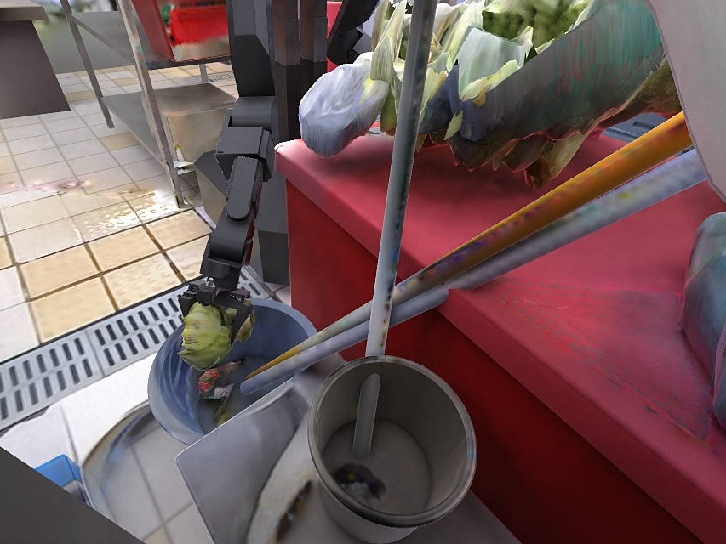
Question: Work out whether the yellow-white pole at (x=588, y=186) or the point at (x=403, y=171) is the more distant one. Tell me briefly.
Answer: I'd go with the point at (x=403, y=171).

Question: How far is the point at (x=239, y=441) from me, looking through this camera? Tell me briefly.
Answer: Close to 0.537 metres.

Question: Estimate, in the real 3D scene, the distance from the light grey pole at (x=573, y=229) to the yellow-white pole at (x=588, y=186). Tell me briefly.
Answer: About 0.046 metres apart.

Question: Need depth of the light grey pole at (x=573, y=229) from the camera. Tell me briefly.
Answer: The depth is 0.374 metres.

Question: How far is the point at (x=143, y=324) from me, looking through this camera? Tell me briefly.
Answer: Approximately 1.008 metres.

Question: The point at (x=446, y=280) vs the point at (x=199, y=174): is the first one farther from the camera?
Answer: no

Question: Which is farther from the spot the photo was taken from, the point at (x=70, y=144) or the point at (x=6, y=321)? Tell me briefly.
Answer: The farther one is the point at (x=70, y=144).

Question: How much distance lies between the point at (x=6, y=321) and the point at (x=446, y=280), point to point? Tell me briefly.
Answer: Just about 1.254 metres.

